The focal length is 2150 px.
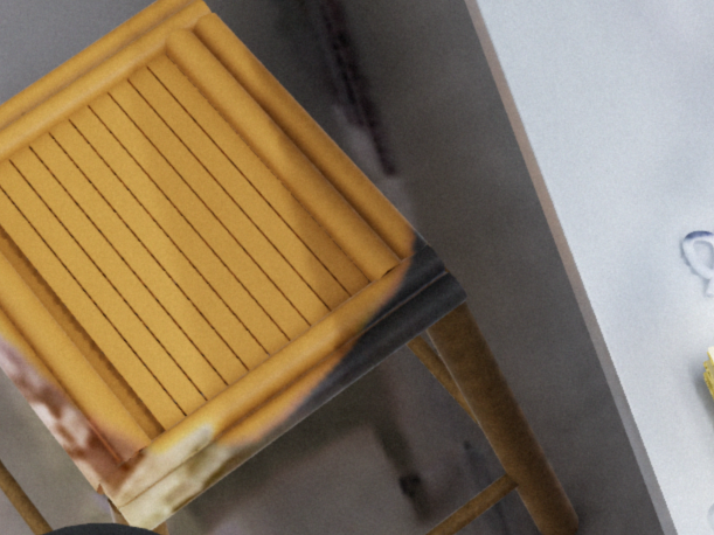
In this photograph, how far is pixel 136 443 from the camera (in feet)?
5.067

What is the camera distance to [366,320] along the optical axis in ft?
5.198

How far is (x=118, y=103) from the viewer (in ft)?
5.566

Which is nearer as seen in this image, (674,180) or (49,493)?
(674,180)

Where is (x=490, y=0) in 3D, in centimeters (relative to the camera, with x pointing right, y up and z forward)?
(8.5, 17.0, 137.6)

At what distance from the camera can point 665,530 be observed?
4.048 ft

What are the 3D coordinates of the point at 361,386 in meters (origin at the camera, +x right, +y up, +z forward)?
(0.005, -0.115, 2.096)

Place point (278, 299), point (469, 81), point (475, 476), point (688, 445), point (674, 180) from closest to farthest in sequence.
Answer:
point (688, 445) → point (674, 180) → point (278, 299) → point (475, 476) → point (469, 81)

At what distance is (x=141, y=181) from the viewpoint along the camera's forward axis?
1.661 m

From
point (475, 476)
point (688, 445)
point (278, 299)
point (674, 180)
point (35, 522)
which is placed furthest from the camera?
point (475, 476)

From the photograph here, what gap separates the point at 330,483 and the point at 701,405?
85.7cm

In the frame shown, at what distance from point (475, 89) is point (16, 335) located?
0.783 m

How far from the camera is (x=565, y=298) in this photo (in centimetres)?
212.3

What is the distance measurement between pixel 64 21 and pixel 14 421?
47.4 centimetres

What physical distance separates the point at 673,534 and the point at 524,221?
97.7 cm

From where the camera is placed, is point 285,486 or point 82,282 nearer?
point 82,282

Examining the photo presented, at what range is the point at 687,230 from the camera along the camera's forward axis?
128.7 cm

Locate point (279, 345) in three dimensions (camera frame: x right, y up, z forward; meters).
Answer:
(-0.057, -0.057, 1.585)

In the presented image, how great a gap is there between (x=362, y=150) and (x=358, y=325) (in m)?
0.661

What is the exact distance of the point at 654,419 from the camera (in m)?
1.231

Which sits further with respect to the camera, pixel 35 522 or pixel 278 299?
pixel 35 522

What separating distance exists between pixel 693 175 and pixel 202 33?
54.1cm

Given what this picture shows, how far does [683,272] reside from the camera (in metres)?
1.274
